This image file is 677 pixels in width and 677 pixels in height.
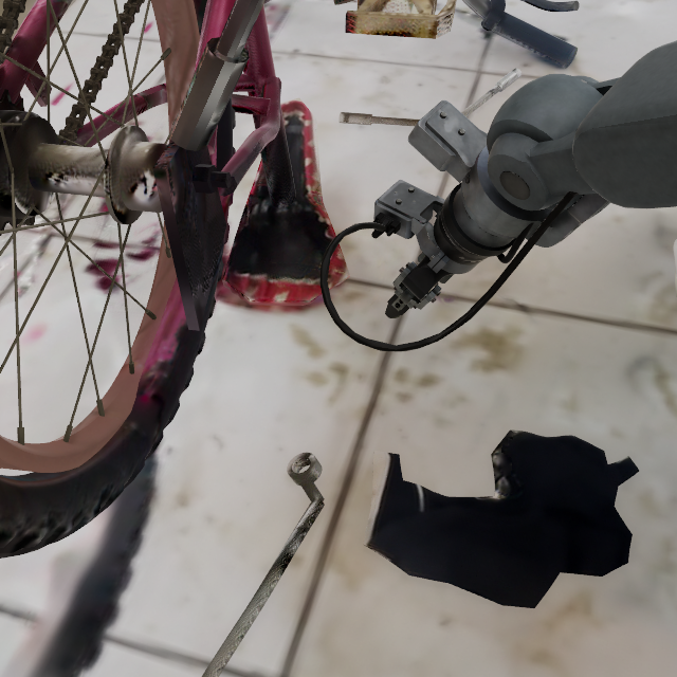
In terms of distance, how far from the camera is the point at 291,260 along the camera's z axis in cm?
93.4

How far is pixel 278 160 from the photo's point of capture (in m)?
0.89

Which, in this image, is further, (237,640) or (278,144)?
(278,144)

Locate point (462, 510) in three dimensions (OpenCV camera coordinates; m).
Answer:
(0.106, 0.147, 0.760)

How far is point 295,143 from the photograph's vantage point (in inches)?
39.08

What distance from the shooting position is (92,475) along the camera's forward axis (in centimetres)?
51.9

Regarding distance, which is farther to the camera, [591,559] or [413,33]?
[591,559]

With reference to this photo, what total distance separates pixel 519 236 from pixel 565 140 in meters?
0.13

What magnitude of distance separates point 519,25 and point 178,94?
0.74 metres

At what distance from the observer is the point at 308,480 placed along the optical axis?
785 millimetres

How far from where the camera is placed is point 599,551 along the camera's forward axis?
0.73 meters

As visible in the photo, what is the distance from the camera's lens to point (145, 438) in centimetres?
57.6

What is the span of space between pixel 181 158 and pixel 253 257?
1.553 ft

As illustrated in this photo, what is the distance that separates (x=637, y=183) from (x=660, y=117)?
5.7cm

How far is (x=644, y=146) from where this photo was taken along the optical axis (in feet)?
1.72

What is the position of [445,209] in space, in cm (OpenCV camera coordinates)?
(9.0, -10.8, 74.5)

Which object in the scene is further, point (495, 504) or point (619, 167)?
point (495, 504)
